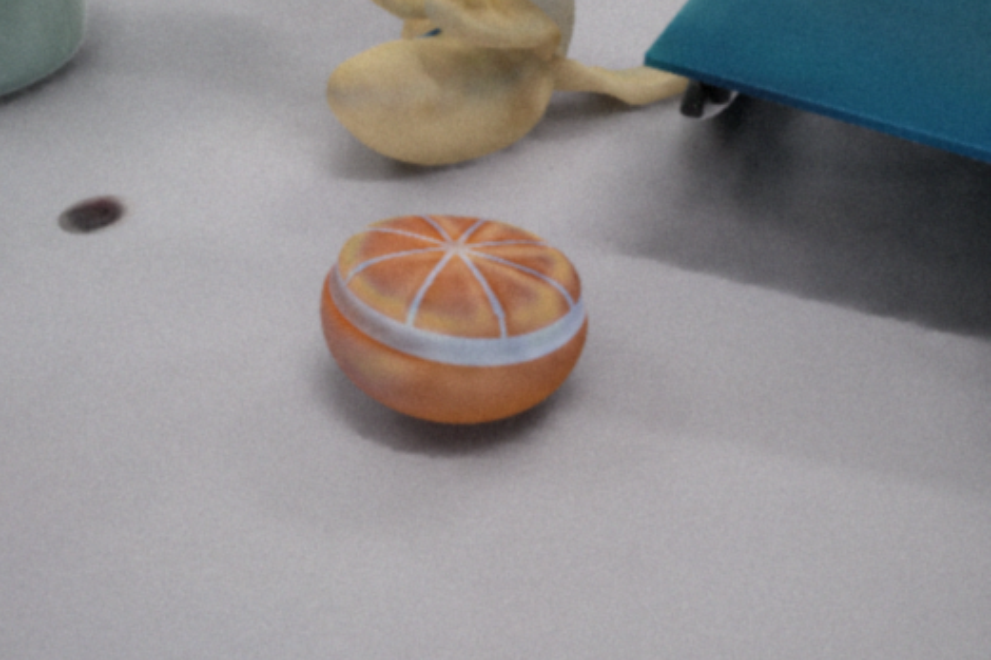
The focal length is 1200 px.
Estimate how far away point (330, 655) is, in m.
0.220
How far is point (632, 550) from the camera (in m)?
0.239
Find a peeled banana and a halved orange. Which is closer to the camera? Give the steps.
Peeled banana: pixel (449, 90), depth ≈ 36.5 cm
Halved orange: pixel (428, 284), depth ≈ 25.5 cm
Depths: 25.5 < 36.5
Answer: halved orange
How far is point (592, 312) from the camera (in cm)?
31.1
